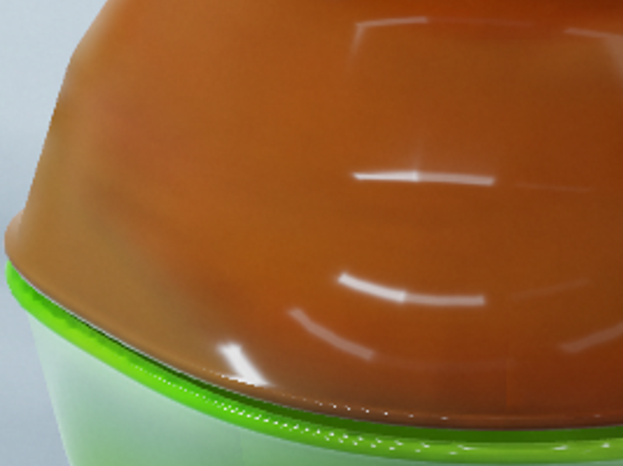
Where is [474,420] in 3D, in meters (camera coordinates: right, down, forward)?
(0.015, 0.017, 0.403)

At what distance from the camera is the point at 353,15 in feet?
1.35

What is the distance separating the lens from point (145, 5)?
438 mm

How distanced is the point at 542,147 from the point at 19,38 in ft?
1.10

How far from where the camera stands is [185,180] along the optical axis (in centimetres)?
42.2

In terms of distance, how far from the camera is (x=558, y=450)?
15.87 inches

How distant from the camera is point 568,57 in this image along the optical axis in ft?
1.34

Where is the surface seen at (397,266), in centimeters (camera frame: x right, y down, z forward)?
(0.8, 0.3, 40.5)

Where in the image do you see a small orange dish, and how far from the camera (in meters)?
[215, 215], 0.417 meters

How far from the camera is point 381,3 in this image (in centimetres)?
41.2

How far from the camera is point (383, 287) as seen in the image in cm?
40.5

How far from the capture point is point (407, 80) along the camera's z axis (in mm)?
408
